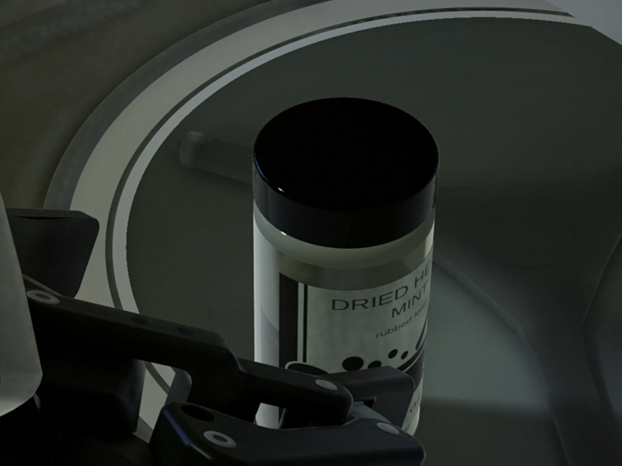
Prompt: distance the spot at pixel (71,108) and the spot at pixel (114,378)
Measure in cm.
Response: Roughly 27.9 cm

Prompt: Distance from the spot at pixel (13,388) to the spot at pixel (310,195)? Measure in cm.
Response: Roughly 20.1 cm

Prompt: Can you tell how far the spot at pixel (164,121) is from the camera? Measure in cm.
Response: Roughly 56.4 cm

